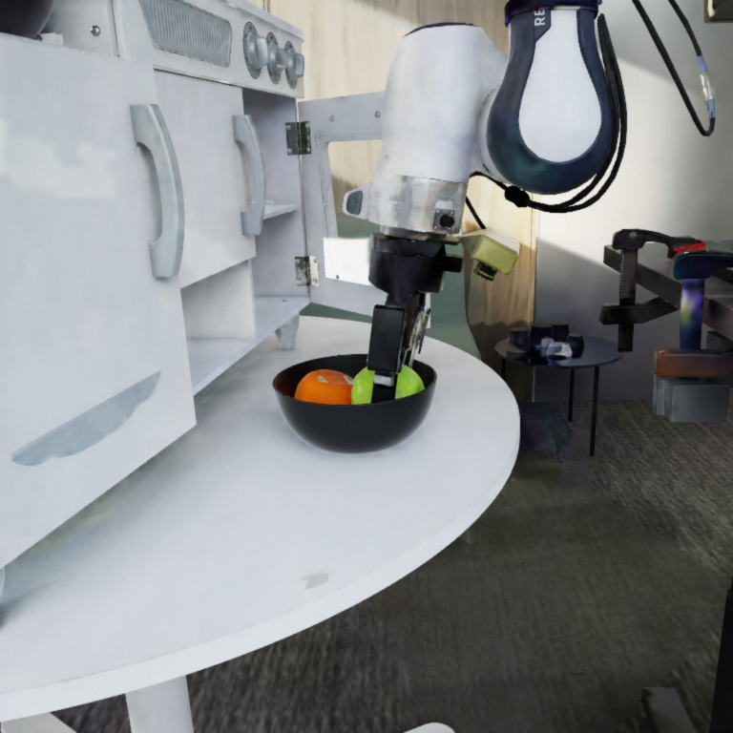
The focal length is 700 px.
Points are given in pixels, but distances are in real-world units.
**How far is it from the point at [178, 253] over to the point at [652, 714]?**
About 112.6 centimeters apart.

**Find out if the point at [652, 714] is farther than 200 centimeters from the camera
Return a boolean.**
False

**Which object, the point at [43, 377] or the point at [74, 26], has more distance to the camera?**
The point at [74, 26] is deeper.

